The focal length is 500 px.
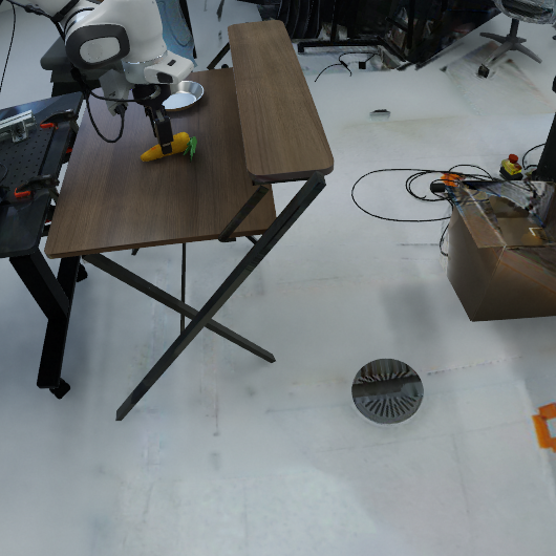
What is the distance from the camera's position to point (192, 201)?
94.5 cm

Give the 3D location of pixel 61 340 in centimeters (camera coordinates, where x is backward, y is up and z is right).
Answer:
(-145.9, -19.6, -67.5)

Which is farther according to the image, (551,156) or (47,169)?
(551,156)

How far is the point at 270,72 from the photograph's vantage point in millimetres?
1002

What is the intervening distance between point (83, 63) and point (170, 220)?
333 mm

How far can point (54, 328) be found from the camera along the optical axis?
58.50 inches

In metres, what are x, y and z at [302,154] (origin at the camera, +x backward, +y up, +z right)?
(-0.820, 0.205, 0.044)

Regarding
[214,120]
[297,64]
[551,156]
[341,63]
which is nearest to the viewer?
[297,64]

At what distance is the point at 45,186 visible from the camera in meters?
0.96

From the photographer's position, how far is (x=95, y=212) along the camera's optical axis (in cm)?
94.2

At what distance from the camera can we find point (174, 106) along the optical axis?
1.16 meters

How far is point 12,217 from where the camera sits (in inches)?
37.07

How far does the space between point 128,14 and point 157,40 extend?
8.0cm

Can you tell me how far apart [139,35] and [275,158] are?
0.33 meters

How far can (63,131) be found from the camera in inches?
44.45

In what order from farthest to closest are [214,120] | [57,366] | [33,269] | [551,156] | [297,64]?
[551,156], [57,366], [33,269], [214,120], [297,64]

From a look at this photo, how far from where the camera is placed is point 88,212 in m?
0.94

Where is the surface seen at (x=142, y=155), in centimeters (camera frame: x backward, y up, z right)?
(-102.0, 26.3, -28.5)

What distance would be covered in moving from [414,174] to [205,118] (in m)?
1.17

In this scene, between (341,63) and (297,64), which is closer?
(297,64)

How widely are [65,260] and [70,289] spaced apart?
13.9cm

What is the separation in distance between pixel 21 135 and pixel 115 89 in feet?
1.37

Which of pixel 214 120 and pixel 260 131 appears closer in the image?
pixel 260 131
